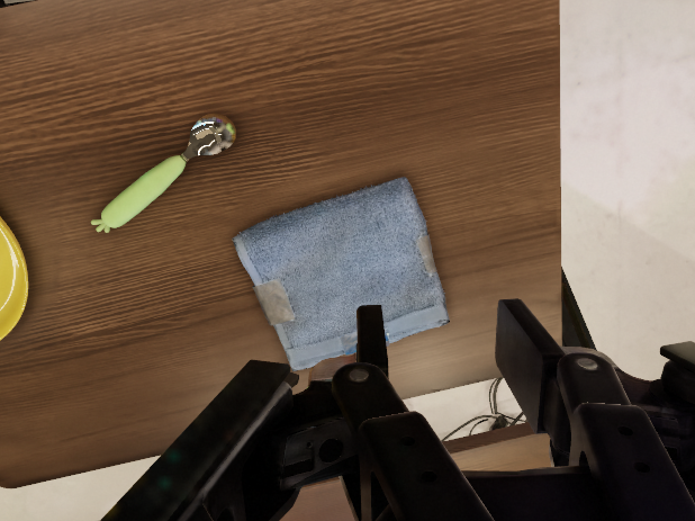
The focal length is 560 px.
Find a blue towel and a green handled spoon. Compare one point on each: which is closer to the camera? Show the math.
Blue towel: at (336, 255), depth ≈ 51.7 cm
Green handled spoon: at (142, 195), depth ≈ 45.8 cm
Comparison: 45.8 < 51.7
Answer: green handled spoon
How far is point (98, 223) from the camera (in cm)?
47.1
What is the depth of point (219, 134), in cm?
45.6
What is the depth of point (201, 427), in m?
0.10
